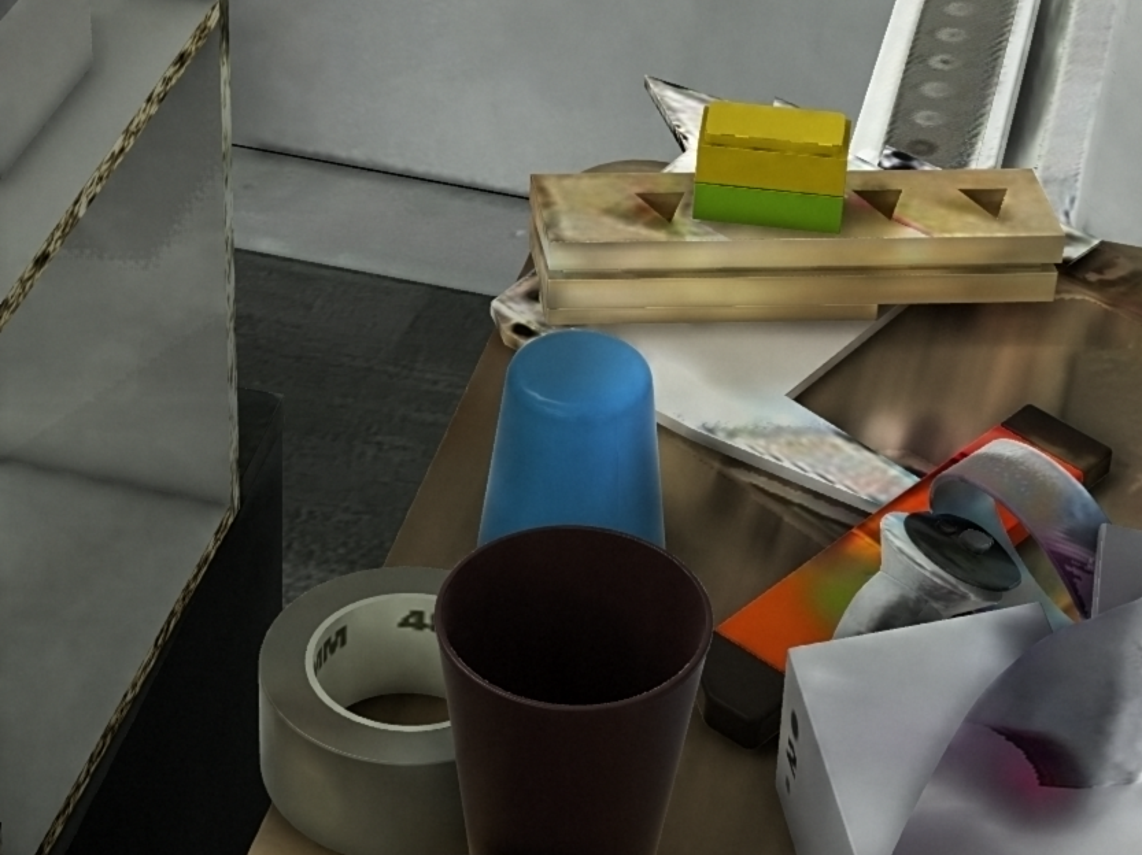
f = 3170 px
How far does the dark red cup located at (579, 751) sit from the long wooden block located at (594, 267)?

1.3ft

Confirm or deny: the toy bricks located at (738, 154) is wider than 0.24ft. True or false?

false

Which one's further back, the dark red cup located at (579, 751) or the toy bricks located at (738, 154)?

the toy bricks

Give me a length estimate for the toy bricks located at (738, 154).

0.2ft

